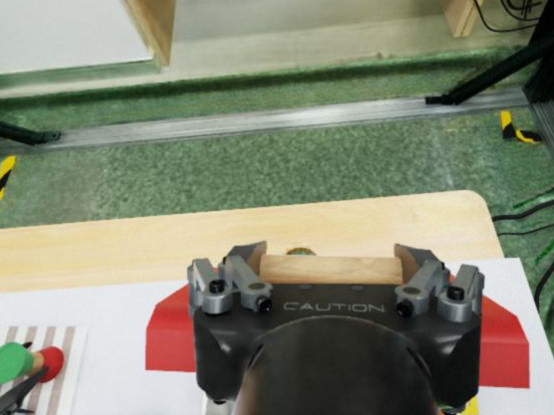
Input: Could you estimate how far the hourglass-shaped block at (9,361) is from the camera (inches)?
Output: 14.6 inches
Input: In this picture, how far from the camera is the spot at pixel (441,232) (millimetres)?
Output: 450 millimetres
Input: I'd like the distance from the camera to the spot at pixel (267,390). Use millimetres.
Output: 74 millimetres
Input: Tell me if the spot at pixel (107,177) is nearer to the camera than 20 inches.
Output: no
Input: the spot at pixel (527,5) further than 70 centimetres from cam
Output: yes
